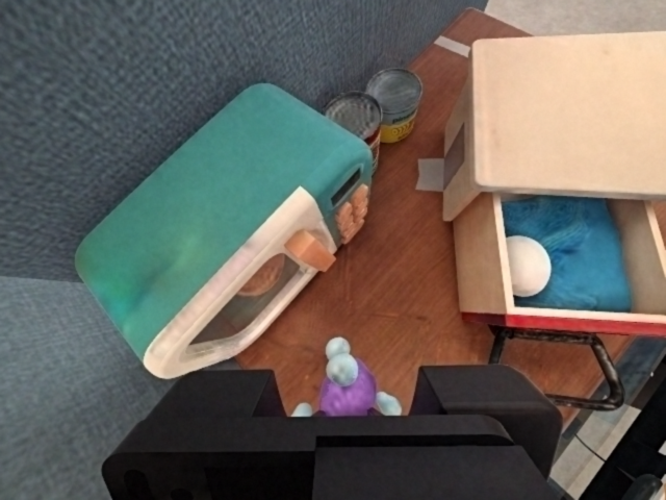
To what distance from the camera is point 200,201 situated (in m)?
0.152

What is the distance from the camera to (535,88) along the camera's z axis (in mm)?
195

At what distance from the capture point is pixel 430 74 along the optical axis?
33.2cm

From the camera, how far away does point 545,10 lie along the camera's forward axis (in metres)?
1.115

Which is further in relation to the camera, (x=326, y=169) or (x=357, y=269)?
(x=357, y=269)

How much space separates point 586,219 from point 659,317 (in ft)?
0.274

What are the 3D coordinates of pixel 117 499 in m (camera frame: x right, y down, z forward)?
(-0.033, 0.038, 0.036)

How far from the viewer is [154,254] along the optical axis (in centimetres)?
14.6

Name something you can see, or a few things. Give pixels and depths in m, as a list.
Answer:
- wooden drawer box [518, 92]: 0.196 m
- teal toy microwave [286, 172]: 0.151 m
- grey tape [446, 167]: 0.281 m

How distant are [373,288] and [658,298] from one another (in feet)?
0.708

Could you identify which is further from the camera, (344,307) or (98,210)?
(344,307)

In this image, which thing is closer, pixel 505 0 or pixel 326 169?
pixel 326 169

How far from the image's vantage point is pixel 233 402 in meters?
0.041

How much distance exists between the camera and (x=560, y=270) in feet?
0.685

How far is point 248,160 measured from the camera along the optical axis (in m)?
0.156

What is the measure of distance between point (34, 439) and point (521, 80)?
493mm

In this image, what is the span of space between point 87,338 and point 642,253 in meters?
0.528

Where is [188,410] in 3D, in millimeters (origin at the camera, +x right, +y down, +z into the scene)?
(-25, 27, 40)
